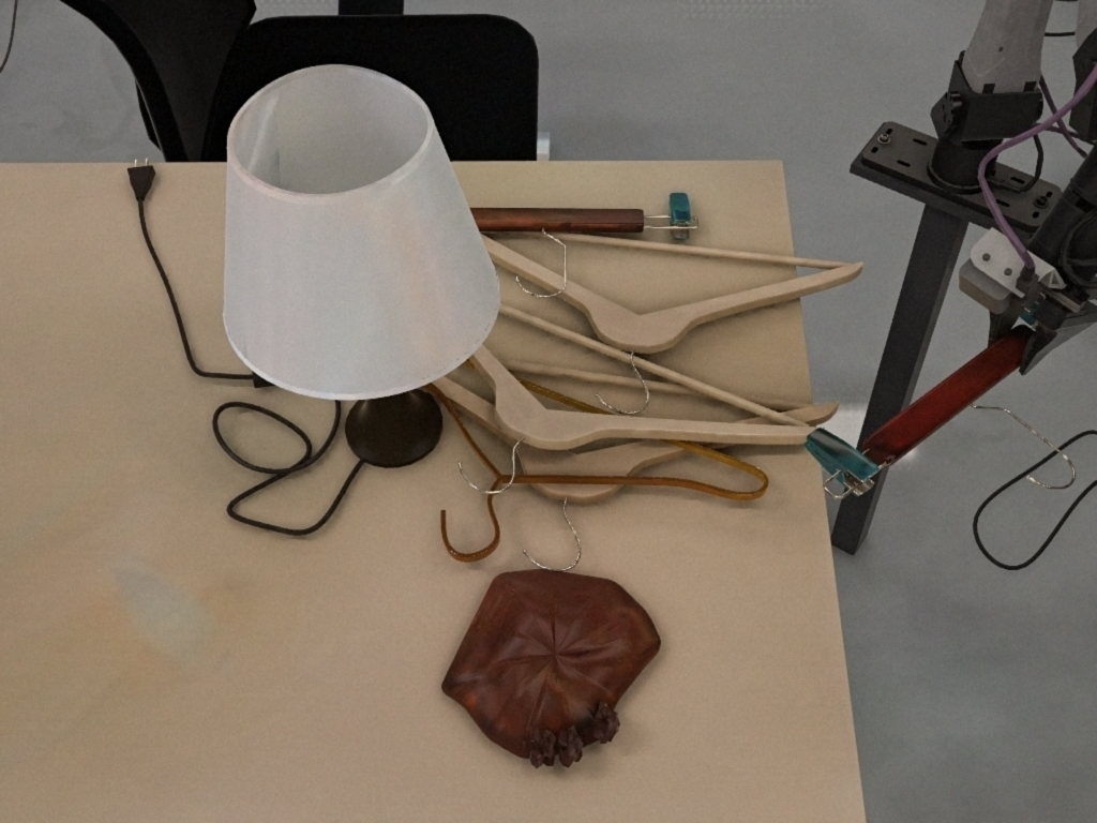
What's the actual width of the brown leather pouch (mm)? 135mm
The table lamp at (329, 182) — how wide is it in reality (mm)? 203mm
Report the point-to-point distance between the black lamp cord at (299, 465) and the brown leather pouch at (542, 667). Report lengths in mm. 307mm
